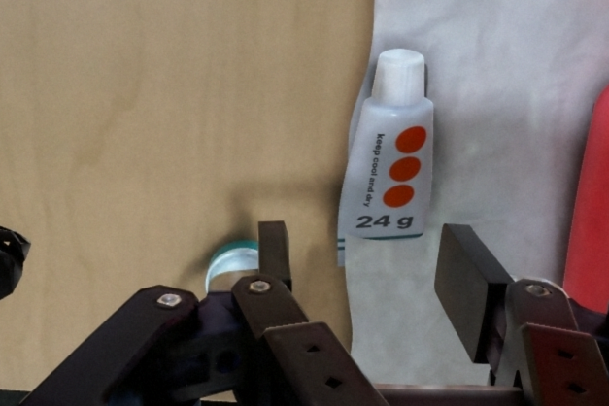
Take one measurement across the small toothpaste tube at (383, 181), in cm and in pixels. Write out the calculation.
Actual size ≈ 3.5 cm
Opposite edges: (344, 178), (431, 185)
Size in pixels = √((431 − 344)² + (185 − 178)²) = 87 px
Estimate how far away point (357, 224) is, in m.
0.245
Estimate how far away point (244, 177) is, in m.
0.242
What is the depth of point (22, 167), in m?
0.239
